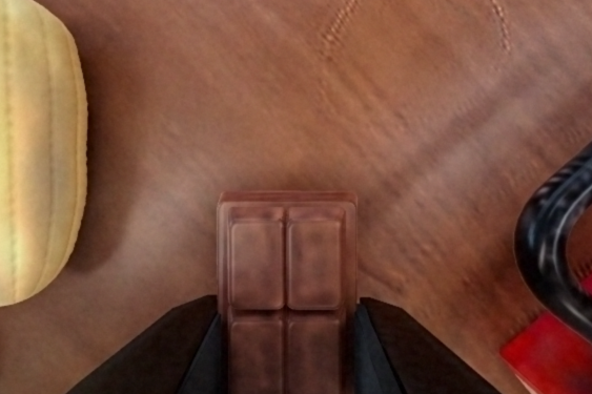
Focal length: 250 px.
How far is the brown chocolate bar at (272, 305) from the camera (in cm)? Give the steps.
True span ≈ 3.0 cm
Endpoints: (217, 305), (356, 305)
Span in pixels = 356 − 217 = 139 px
Depth = focal length × true span / span in pixels = 250 × 3.0 / 139 = 5.4 cm
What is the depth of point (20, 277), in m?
0.066
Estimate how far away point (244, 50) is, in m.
0.091
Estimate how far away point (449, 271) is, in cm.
9.2
